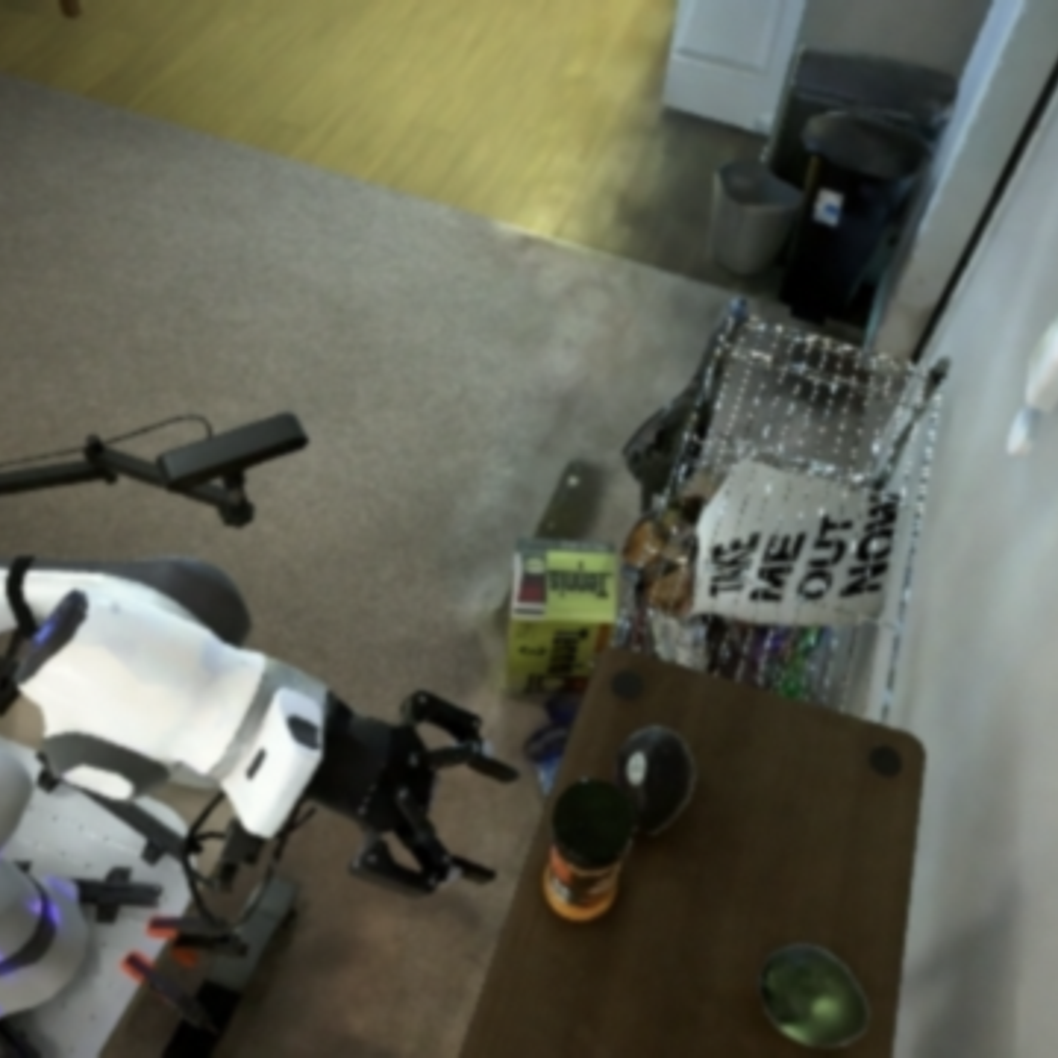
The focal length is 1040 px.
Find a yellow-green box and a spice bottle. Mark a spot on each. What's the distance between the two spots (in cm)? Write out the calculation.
Yellow-green box: pixel (542, 603), depth ≈ 224.1 cm
Spice bottle: pixel (577, 891), depth ≈ 73.8 cm
Offset in the image plane ≈ 16.7 cm
Depth offset = 224.1 - 73.8 = 150.3 cm
Straight-line distance = √(offset in the image plane² + depth offset²) = √(16.7² + 150.3²) = 151.2 cm
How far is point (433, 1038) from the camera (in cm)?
200.3
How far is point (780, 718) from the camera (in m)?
0.901
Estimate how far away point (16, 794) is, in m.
1.110
